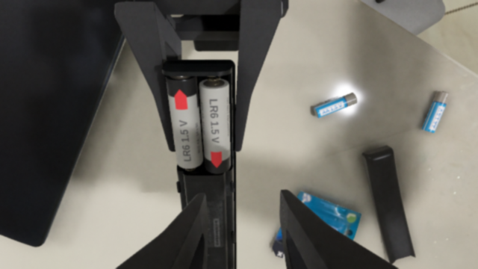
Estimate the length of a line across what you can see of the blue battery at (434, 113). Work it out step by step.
Real size ≈ 4.9 cm
Endpoints: (427, 131), (444, 92)
Size in pixels = √((444 − 427)² + (131 − 92)²) = 43 px
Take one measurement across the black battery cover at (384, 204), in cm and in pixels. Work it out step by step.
Real size ≈ 3.5 cm
Endpoints: (374, 207), (402, 201)
Size in pixels = √((402 − 374)² + (207 − 201)²) = 29 px
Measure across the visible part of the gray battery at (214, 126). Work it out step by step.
Real size ≈ 1.4 cm
Endpoints: (202, 127), (230, 125)
Size in pixels = √((230 − 202)² + (127 − 125)²) = 28 px
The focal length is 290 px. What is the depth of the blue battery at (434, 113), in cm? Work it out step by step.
Distance = focal length × real size / size in pixels = 290 × 4.9 / 43 = 33.0 cm
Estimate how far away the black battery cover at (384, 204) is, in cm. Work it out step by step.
Distance = focal length × real size / size in pixels = 290 × 3.5 / 29 = 35.0 cm
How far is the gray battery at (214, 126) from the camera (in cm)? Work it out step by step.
Distance = focal length × real size / size in pixels = 290 × 1.4 / 28 = 14.5 cm
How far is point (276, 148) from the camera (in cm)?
37.1
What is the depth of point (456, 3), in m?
1.100
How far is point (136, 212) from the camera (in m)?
0.386
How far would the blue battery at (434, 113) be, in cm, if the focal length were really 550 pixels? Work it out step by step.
Distance = focal length × real size / size in pixels = 550 × 4.9 / 43 = 62.7 cm
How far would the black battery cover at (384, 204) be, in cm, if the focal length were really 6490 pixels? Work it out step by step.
Distance = focal length × real size / size in pixels = 6490 × 3.5 / 29 = 783.3 cm
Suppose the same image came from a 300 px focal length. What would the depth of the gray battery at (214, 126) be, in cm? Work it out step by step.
Distance = focal length × real size / size in pixels = 300 × 1.4 / 28 = 15.0 cm
